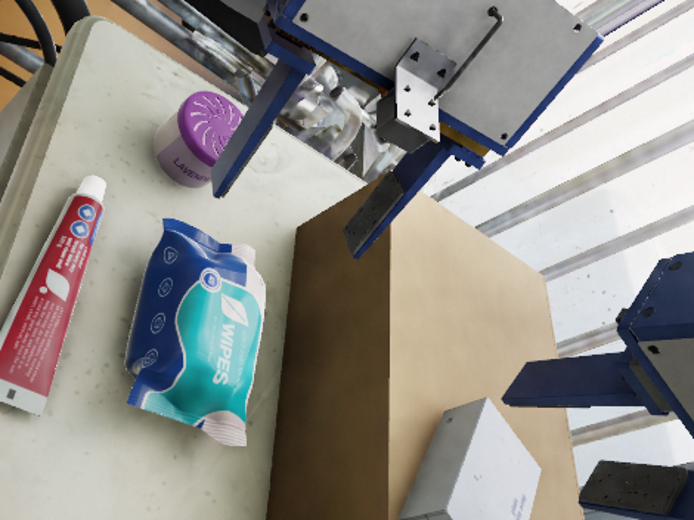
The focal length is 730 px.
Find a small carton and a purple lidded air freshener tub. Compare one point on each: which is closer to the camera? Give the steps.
Small carton: pixel (488, 501), depth ≈ 39.5 cm
Purple lidded air freshener tub: pixel (172, 141), depth ≈ 51.6 cm
Comparison: 39.5 < 51.6
Answer: small carton
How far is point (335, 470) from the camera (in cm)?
43.2
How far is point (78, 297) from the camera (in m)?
0.438
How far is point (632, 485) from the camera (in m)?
0.349
